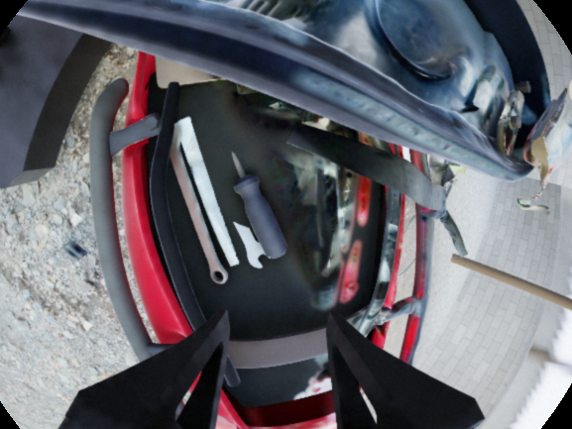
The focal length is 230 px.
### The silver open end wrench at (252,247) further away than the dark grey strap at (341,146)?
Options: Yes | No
Yes

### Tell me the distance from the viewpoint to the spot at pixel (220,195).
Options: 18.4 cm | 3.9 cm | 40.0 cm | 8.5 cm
18.4 cm

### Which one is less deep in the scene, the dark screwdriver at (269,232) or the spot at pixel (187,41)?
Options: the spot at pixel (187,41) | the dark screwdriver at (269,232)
the spot at pixel (187,41)

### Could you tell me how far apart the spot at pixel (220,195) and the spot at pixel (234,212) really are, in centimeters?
1.8 cm

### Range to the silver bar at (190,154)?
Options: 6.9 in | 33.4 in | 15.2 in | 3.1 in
6.9 in

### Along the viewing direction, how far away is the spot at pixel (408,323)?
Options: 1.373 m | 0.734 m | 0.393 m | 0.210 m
0.210 m

